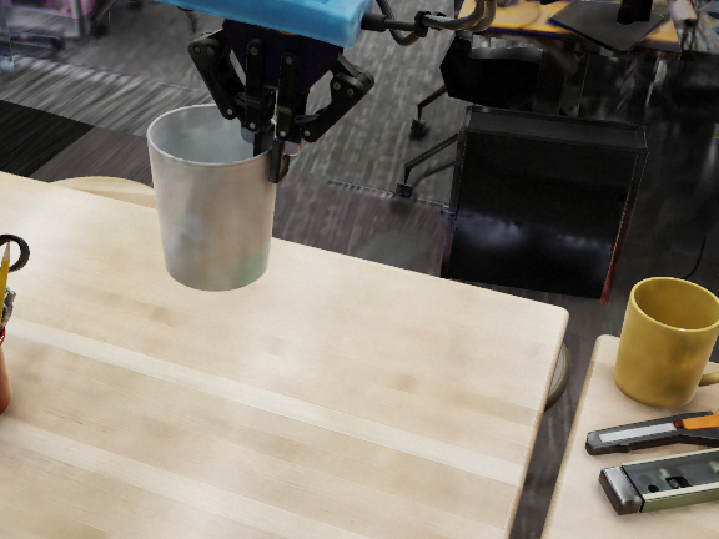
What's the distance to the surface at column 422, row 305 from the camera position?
40.9 in.
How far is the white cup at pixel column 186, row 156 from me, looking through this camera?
28.5 in.
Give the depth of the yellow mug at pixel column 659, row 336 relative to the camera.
34.3 in.
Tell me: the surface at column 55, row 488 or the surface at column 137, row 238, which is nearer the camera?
The surface at column 55, row 488.
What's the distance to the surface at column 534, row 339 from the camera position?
39.4 in.
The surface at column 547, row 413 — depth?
92.5 in.
